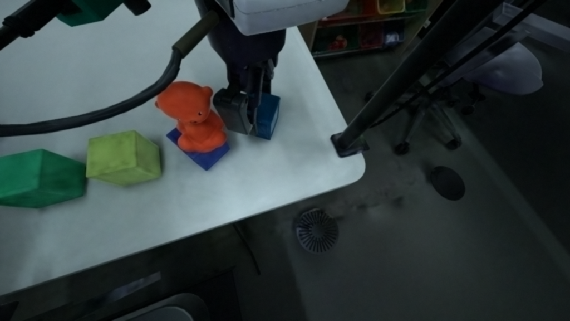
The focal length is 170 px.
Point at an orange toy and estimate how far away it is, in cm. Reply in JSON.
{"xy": [175, 102], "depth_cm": 16.5}
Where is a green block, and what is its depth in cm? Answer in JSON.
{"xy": [23, 171], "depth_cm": 19.7}
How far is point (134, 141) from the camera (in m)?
0.221
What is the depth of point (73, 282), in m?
0.674
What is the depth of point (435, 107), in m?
1.018
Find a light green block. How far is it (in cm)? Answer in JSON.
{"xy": [104, 155], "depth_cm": 21.1}
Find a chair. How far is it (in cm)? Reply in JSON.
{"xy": [493, 66], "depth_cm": 72.6}
